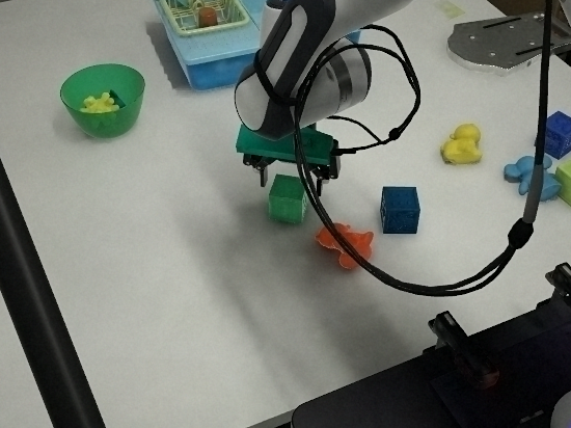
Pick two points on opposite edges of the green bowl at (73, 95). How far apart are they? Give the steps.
Actual size ≈ 14.9 cm
Opposite edges: (71, 117), (144, 80)
Apparent size = √((144 − 71)² + (117 − 80)²) = 82 px
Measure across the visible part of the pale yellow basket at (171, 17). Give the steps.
Actual size ≈ 14.9 cm
Opposite edges: (167, 16), (239, 2)
Apparent size = √((239 − 167)² + (16 − 2)²) = 73 px
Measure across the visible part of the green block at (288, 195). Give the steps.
Actual size ≈ 7.4 cm
Opposite edges: (284, 221), (292, 176)
Apparent size = √((292 − 284)² + (221 − 176)²) = 46 px
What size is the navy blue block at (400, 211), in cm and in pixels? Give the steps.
Actual size ≈ 7.5 cm
Opposite edges: (400, 186), (400, 233)
Apparent size = 233 − 186 = 47 px
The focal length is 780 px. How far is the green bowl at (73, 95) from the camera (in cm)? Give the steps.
Depth = focal length × actual size / apparent size = 780 × 14.9 / 82 = 141.7 cm
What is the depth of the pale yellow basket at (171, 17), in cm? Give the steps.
Depth = focal length × actual size / apparent size = 780 × 14.9 / 73 = 159.2 cm
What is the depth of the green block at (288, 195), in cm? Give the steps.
Depth = focal length × actual size / apparent size = 780 × 7.4 / 46 = 125.5 cm
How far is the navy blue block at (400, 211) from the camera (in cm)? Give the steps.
Depth = focal length × actual size / apparent size = 780 × 7.5 / 47 = 124.5 cm
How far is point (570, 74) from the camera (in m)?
1.581
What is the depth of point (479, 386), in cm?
89.5
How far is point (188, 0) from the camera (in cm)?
164.3
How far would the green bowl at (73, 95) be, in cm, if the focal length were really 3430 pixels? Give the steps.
Depth = focal length × actual size / apparent size = 3430 × 14.9 / 82 = 623.3 cm
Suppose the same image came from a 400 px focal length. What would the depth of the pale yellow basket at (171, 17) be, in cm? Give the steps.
Depth = focal length × actual size / apparent size = 400 × 14.9 / 73 = 81.6 cm
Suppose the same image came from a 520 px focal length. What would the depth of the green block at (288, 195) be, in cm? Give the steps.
Depth = focal length × actual size / apparent size = 520 × 7.4 / 46 = 83.7 cm
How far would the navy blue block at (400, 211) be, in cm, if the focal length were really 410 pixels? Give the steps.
Depth = focal length × actual size / apparent size = 410 × 7.5 / 47 = 65.4 cm
